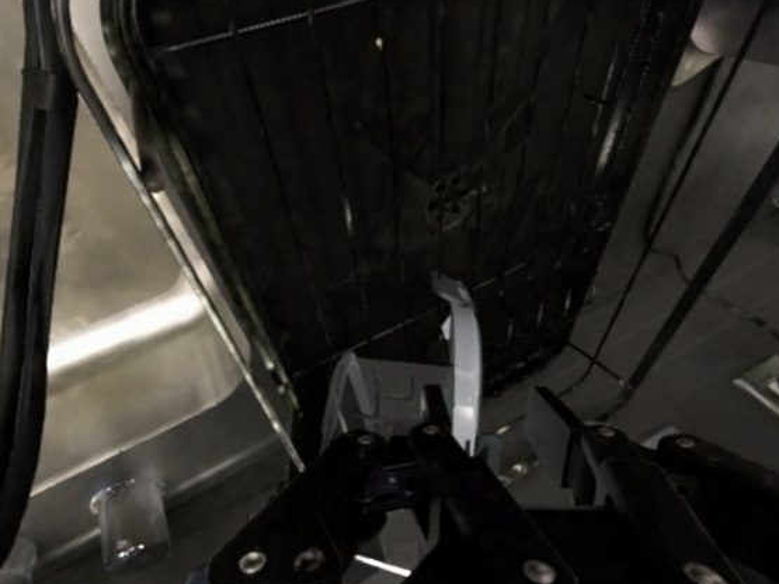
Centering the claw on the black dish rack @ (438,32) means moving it 1.6cm left and 14.9cm up.
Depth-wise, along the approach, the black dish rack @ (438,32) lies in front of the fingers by 7.0cm.
